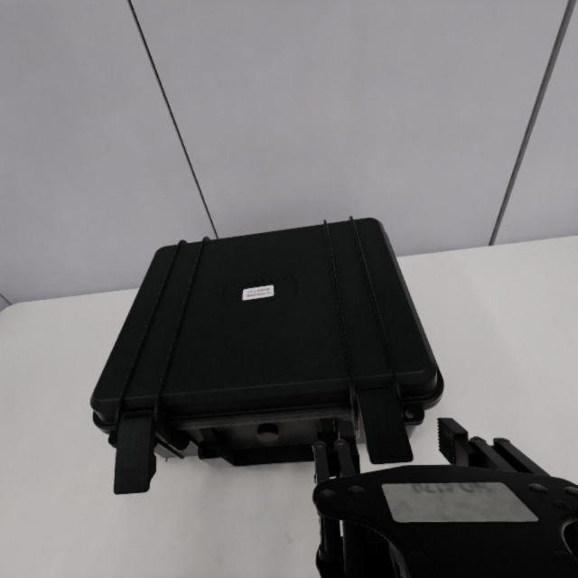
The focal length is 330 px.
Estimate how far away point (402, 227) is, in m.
0.478
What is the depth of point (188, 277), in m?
0.339
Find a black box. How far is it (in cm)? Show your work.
Location: (219, 380)
Endpoints: (102, 371), (425, 333)
Apparent size = sqrt((425 - 102)^2 + (371 - 333)^2) = 325 px
True size ≈ 25.7 cm
Depth = focal length * true size / apparent size = 330 * 25.7 / 325 = 26.1 cm
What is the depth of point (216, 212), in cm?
46.2
